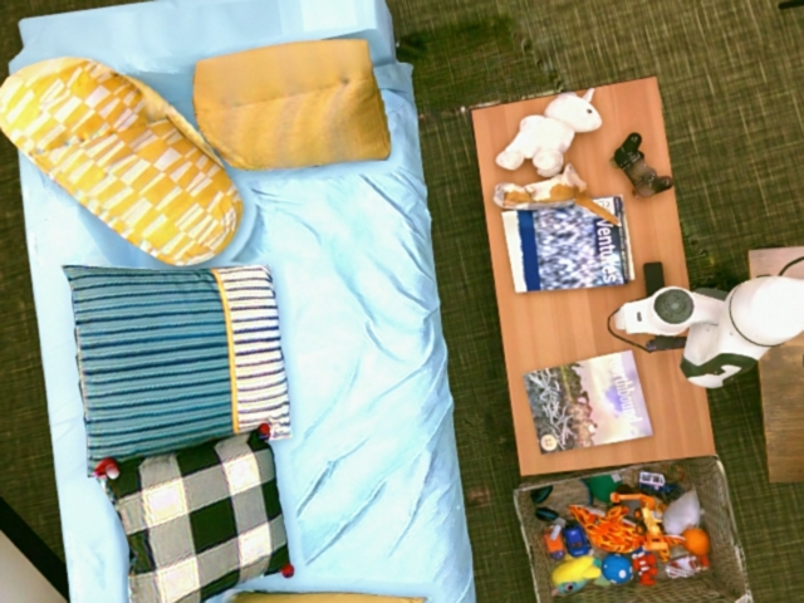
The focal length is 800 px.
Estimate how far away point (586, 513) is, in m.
2.23
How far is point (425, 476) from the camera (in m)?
1.97
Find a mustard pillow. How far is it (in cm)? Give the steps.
Pixel: (284, 119)
Edge pixels: (194, 115), (381, 97)
Size in pixels = sqrt((381 - 194)^2 + (115 - 97)^2) = 188 px
Real size: about 45.2 cm
Depth = focal length * real size / size in pixels = 800 * 45.2 / 188 = 192.3 cm
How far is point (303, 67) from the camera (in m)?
1.83
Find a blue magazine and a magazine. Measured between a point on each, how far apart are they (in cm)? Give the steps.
Blue magazine: pixel (538, 248), depth: about 191.7 cm
Magazine: pixel (570, 410), depth: about 188.5 cm
Offset in the image plane: about 38.8 cm
Depth offset = 191.7 - 188.5 = 3.2 cm
Distance = sqrt(offset in the image plane^2 + depth offset^2) = sqrt(38.8^2 + 3.2^2) = 38.9 cm
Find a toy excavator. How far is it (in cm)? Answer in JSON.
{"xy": [650, 523], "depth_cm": 221.0}
